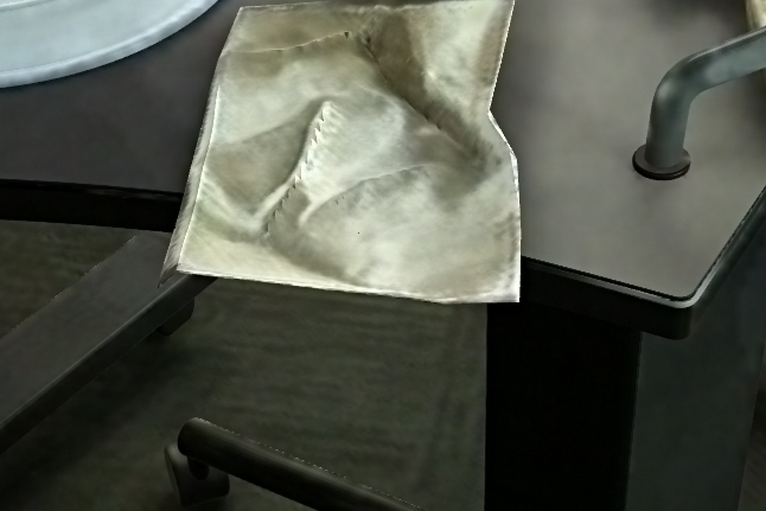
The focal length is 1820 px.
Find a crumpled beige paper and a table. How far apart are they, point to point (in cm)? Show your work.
Crumpled beige paper: pixel (371, 146), depth: about 58.6 cm
Table: pixel (569, 421), depth: about 70.9 cm
Gap across the image: about 11.4 cm
Depth gap = 70.9 - 58.6 = 12.3 cm
Straight-line distance = sqrt(gap across the image^2 + depth gap^2) = sqrt(11.4^2 + 12.3^2) = 16.8 cm
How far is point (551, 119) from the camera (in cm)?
60.6
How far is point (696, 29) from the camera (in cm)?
64.3
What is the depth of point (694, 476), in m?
0.89
